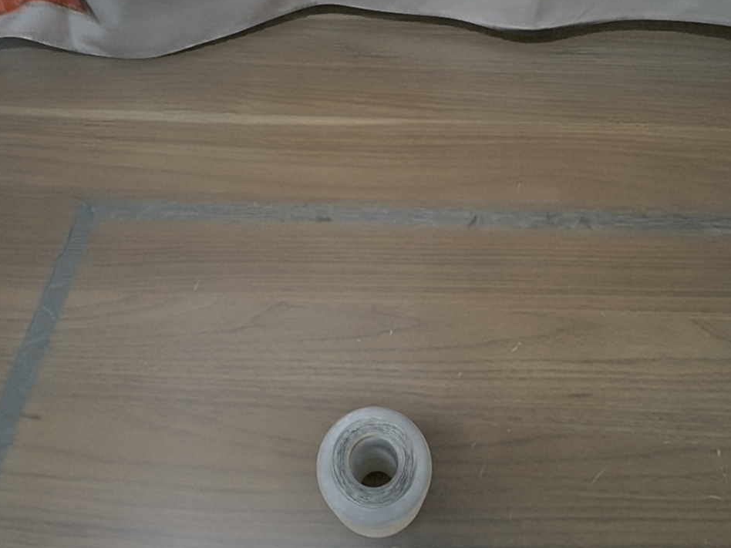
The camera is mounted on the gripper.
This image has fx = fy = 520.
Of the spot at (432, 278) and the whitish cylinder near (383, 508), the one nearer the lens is the whitish cylinder near (383, 508).
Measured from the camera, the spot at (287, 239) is 389 mm away.
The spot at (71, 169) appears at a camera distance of 429 mm.
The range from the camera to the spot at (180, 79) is 476 mm.
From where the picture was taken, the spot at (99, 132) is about 447 mm away.
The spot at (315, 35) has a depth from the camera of 499 mm.
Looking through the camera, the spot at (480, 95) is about 454 mm away.
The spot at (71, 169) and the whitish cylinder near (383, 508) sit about 379 mm from each other.
